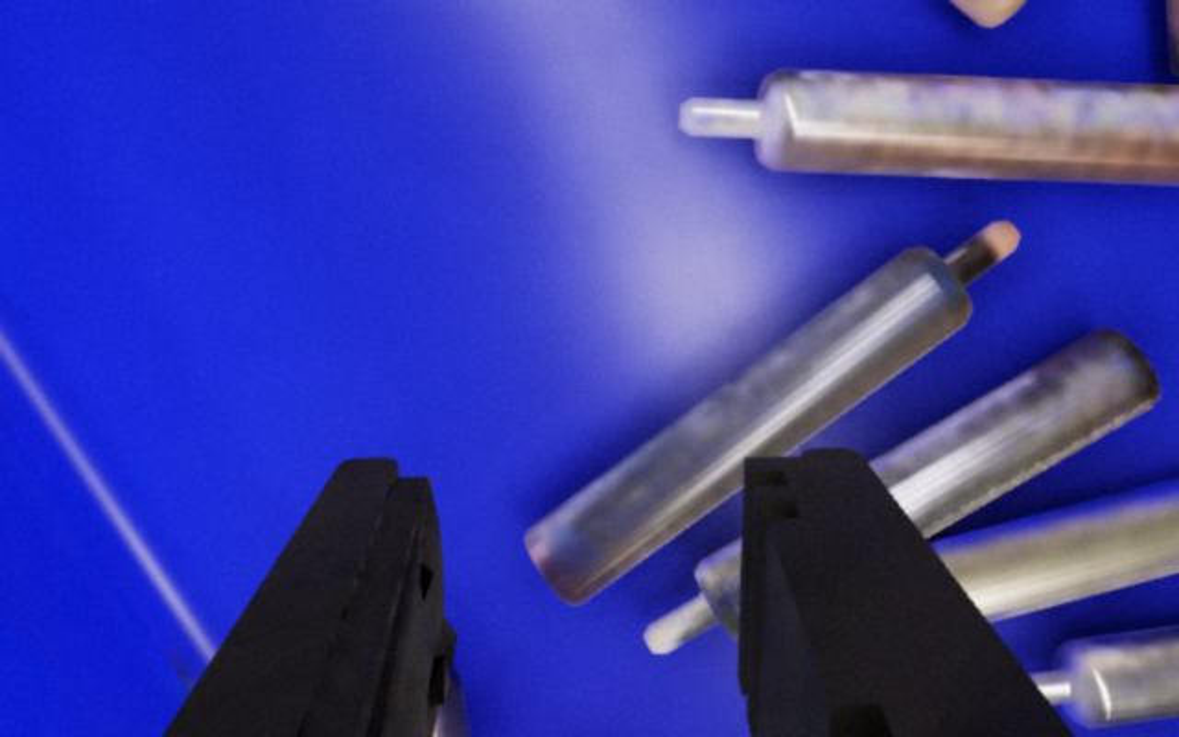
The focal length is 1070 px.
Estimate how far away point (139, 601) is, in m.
0.125
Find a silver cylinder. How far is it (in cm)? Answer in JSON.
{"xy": [1039, 411], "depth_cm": 11.9}
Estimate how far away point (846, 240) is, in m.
0.123
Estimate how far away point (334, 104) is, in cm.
11.7
